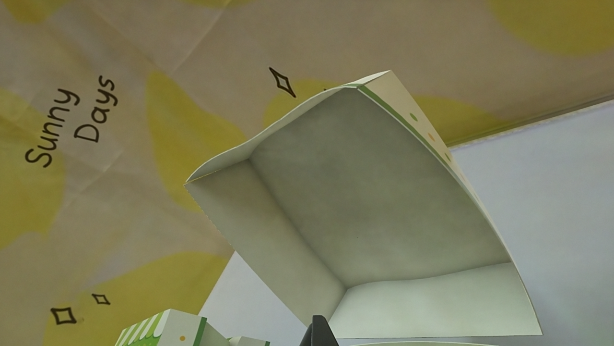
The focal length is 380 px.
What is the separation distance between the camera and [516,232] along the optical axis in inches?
11.76

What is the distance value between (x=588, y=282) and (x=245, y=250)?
213mm

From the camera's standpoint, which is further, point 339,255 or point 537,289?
point 537,289

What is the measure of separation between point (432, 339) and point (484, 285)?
0.146m

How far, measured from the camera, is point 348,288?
0.233 meters

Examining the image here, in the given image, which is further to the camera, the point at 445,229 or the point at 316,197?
the point at 316,197

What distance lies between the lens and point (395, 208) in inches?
7.34

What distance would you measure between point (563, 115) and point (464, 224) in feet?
0.791

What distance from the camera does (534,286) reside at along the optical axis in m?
0.262

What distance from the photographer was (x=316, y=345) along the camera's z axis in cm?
8.7

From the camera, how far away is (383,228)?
197 mm

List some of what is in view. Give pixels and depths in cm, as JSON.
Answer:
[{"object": "green white burger box", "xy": [362, 153], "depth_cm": 17.5}]

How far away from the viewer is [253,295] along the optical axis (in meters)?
0.555

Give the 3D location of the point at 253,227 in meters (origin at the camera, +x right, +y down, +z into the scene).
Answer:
(-0.029, 0.030, 0.211)

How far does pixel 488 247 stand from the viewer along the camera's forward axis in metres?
0.170

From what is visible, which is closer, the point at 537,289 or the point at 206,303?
the point at 537,289

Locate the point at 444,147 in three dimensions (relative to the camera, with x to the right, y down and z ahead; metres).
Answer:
(0.050, -0.009, 0.140)

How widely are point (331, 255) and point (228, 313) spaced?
1.358 feet
